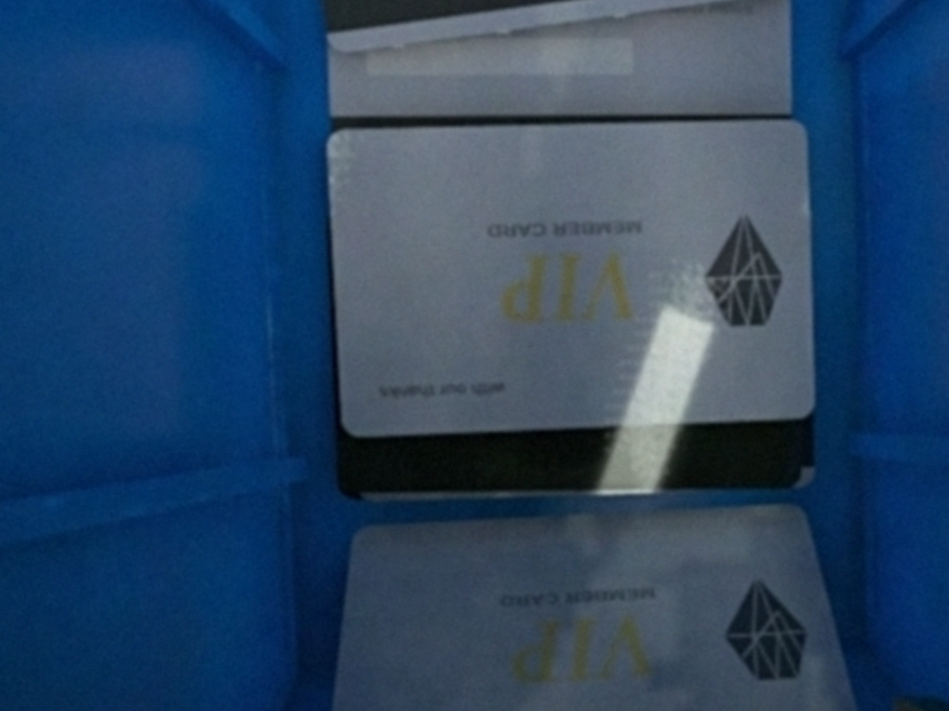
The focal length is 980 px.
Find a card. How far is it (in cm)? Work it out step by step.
Location: (677, 268)
Edge pixels: (334, 283), (810, 269)
Size in the image = sqrt((810 - 334)^2 + (283 - 269)^2) = 476 px
Real size: about 8.6 cm
Depth = focal length * real size / size in the image = 980 * 8.6 / 476 = 17.7 cm
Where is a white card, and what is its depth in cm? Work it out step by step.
Location: (589, 680)
Edge pixels: (336, 670), (837, 635)
Size in the image = sqrt((837 - 336)^2 + (670 - 635)^2) = 502 px
Real size: about 8.6 cm
Depth = focal length * real size / size in the image = 980 * 8.6 / 502 = 16.8 cm
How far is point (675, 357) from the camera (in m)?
0.18
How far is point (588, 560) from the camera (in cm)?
18.1
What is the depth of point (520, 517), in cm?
18.8
